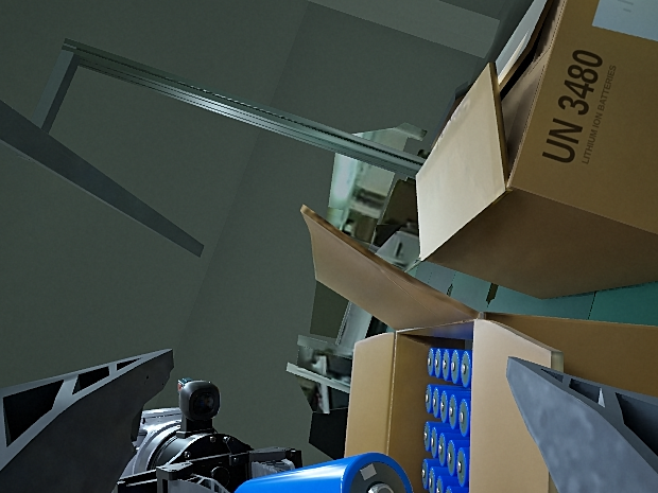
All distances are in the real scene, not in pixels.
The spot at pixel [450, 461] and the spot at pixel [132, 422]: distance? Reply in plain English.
roughly 0.586 meters
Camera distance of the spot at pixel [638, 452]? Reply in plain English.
0.069 meters from the camera.
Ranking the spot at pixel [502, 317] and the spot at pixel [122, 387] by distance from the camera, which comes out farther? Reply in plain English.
The spot at pixel [502, 317], I'd say.
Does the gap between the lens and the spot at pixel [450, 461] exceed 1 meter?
no
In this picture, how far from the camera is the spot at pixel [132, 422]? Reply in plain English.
Depth: 0.099 meters.
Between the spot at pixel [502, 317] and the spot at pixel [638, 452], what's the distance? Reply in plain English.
I get 0.307 meters.
